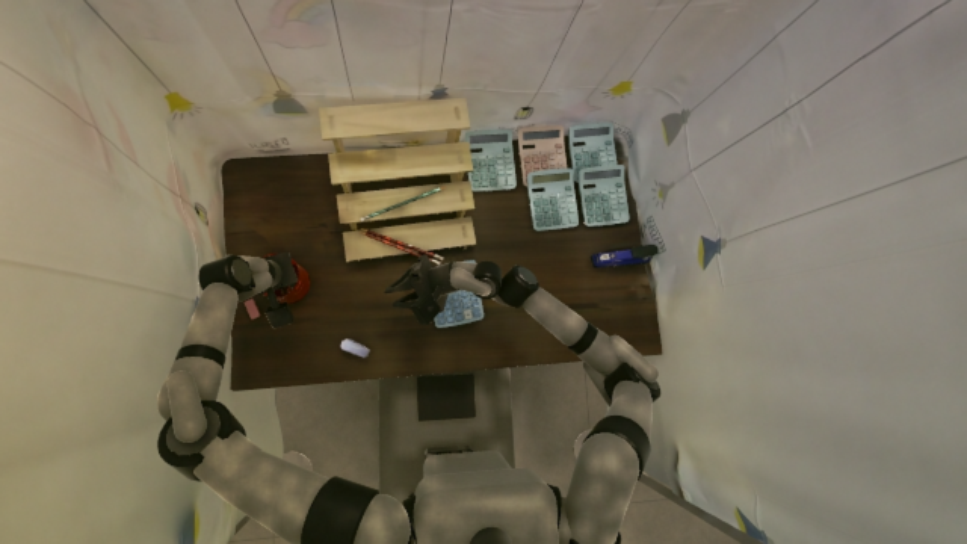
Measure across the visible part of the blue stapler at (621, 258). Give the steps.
Real span ≈ 16.6 cm
Opposite edges: (592, 264), (658, 251)
Apparent span = √((658 - 592)² + (264 - 251)²) = 67 px
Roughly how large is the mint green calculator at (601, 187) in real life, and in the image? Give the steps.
Real span ≈ 15.5 cm
Opposite edges: (599, 166), (606, 224)
Apparent span = √((606 - 599)² + (224 - 166)²) = 58 px
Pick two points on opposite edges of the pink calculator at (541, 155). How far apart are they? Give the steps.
Real span ≈ 12.2 cm
Opposite edges: (520, 157), (564, 153)
Apparent span = √((564 - 520)² + (157 - 153)²) = 44 px
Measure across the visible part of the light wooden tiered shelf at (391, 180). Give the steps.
Real span ≈ 27.6 cm
Opposite edges: (337, 184), (463, 175)
Apparent span = √((463 - 337)² + (184 - 175)²) = 126 px
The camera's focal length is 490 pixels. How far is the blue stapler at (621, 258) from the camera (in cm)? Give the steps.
Distance = focal length · real span / apparent span = 490 · 16.6 / 67 = 121.4 cm
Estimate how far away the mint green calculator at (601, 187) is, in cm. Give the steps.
Distance = focal length · real span / apparent span = 490 · 15.5 / 58 = 130.9 cm
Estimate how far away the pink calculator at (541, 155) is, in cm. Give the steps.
Distance = focal length · real span / apparent span = 490 · 12.2 / 44 = 135.9 cm
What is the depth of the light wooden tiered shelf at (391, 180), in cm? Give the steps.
Distance = focal length · real span / apparent span = 490 · 27.6 / 126 = 107.3 cm
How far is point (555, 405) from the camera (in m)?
1.945
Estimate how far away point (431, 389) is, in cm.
169.6
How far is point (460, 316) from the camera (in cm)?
119.6
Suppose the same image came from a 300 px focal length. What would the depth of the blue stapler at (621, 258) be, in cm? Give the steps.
Distance = focal length · real span / apparent span = 300 · 16.6 / 67 = 74.3 cm
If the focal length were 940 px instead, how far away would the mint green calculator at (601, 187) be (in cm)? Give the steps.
Distance = focal length · real span / apparent span = 940 · 15.5 / 58 = 251.2 cm
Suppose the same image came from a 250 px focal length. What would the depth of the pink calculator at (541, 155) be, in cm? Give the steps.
Distance = focal length · real span / apparent span = 250 · 12.2 / 44 = 69.3 cm
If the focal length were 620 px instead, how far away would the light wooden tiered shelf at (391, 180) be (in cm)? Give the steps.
Distance = focal length · real span / apparent span = 620 · 27.6 / 126 = 135.8 cm
